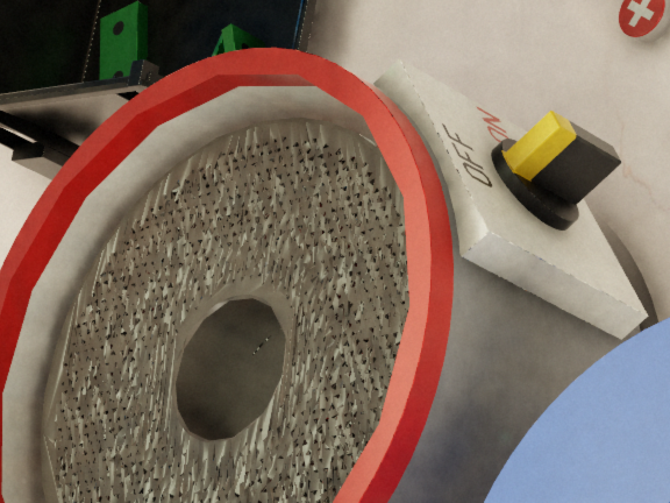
Is the spot at (483, 333) or the spot at (560, 34) the nearer one? Answer in a sentence.
The spot at (483, 333) is the nearer one.

distance from camera to the spot at (265, 33)? Round it. Tell me briefly.
Roughly 1.4 m from the viewpoint.

Quick one: depth of the spot at (342, 37)? Round it. Tell me briefly.
1.4 m or so.

What distance separates the spot at (579, 307) from the camera? Round it. Tell me briefly.
Roughly 1.2 m from the viewpoint.

How far are the spot at (579, 307) and the spot at (342, 37) from each other? Round it. Tell me briefly.
~0.3 m

How far does the camera sit from the spot at (614, 104)? Round it. Answer in a sentence.
That's 1.3 m.

